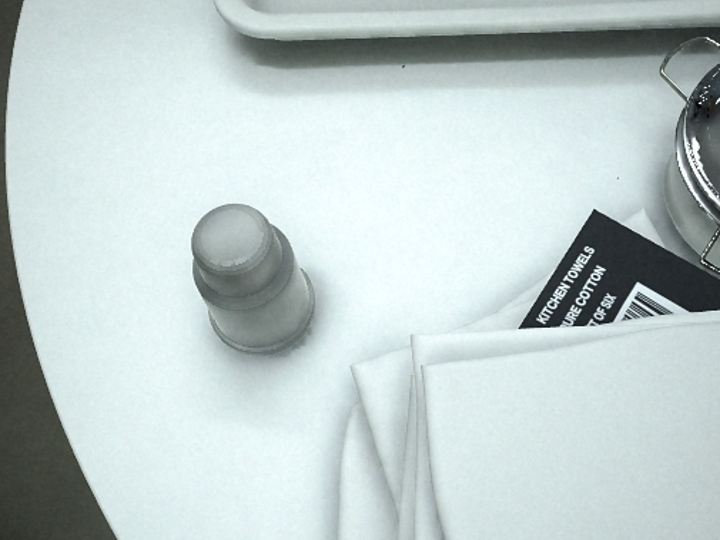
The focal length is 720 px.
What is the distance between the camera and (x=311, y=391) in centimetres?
29.8

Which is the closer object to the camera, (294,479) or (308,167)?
(294,479)

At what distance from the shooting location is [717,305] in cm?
26.2

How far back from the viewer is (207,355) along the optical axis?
12.07 inches

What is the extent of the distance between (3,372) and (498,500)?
1036 mm

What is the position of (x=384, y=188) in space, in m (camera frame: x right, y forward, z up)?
(0.011, 0.336, 0.038)

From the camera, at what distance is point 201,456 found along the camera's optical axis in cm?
28.9

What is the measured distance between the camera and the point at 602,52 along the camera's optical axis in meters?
0.36

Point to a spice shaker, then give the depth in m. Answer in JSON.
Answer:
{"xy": [268, 319], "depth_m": 0.276}

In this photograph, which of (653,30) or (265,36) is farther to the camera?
(653,30)

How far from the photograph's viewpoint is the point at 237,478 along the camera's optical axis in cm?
28.5

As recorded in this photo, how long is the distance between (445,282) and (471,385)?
10.8 centimetres

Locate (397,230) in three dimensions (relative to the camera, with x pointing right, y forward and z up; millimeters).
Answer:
(17, 327, 18)

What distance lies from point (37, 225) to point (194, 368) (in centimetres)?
10.5

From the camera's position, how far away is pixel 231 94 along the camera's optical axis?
1.187 ft

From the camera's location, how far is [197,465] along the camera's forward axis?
0.29 metres

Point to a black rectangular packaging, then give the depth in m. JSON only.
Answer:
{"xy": [628, 268], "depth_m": 0.270}

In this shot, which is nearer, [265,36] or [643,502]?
[643,502]

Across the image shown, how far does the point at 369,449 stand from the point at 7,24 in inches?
53.26
